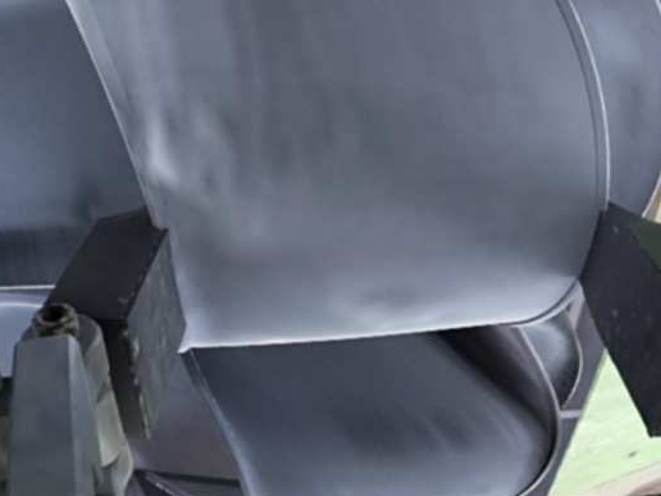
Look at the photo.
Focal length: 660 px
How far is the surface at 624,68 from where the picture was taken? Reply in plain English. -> The distance between the lens and the surface at 624,68 is 14.4 centimetres.
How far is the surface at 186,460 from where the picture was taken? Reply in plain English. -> The distance between the lens and the surface at 186,460 is 24.3 centimetres.
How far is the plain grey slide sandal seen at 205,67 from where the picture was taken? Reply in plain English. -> The distance between the lens and the plain grey slide sandal seen at 205,67 is 9.0 centimetres.
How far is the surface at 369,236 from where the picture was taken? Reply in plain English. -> The distance between the lens and the surface at 369,236 is 10.1 centimetres.
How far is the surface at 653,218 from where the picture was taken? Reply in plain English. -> The distance between the lens and the surface at 653,218 is 21.4 centimetres.
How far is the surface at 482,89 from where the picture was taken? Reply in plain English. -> The distance between the lens and the surface at 482,89 is 9.6 centimetres.
